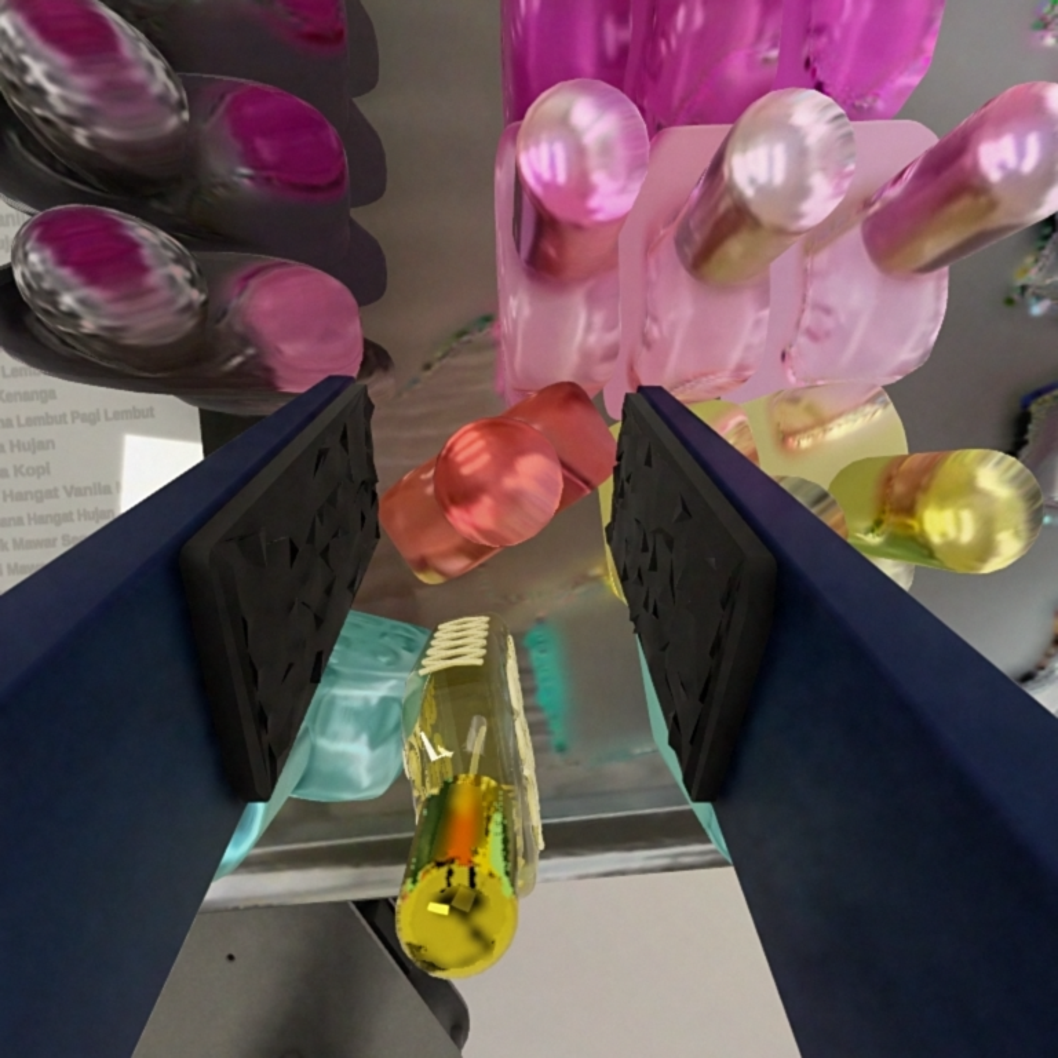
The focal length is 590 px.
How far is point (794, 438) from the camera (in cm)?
13.6
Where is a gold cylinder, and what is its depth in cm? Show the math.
Location: (475, 814)
Endpoints: (457, 774), (457, 979)
Apparent size = 979 - 774 = 205 px
True size ≈ 3.7 cm
Depth = focal length · true size / apparent size = 590 · 3.7 / 205 = 10.6 cm
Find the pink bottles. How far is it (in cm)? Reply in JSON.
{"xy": [572, 263], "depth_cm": 11.3}
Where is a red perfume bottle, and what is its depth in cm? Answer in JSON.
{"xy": [533, 455], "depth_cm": 9.3}
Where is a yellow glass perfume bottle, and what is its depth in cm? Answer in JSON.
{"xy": [459, 706], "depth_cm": 13.4}
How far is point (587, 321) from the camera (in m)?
0.126
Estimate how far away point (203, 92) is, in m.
0.110
